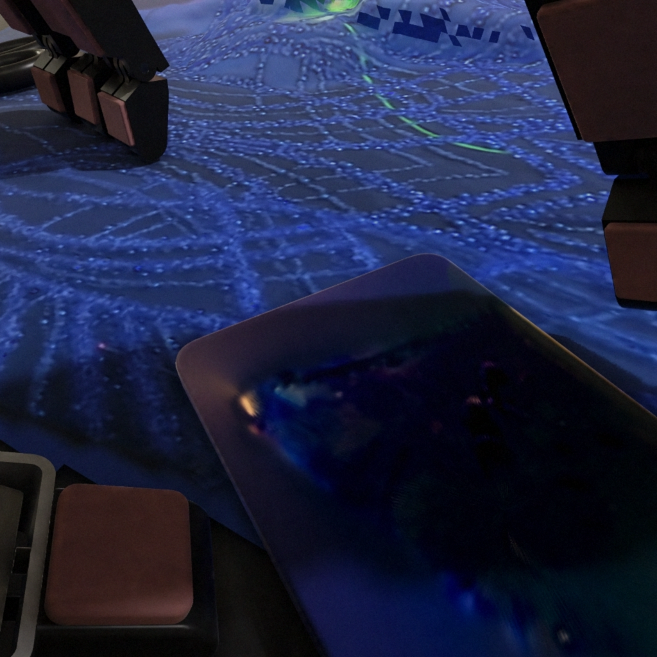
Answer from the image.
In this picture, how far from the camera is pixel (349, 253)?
about 21.6 centimeters

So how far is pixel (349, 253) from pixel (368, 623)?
about 13.0 centimeters

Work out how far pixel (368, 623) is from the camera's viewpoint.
about 11.0 centimeters

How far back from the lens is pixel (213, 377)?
about 16.2 centimeters

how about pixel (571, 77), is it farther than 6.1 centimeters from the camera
yes

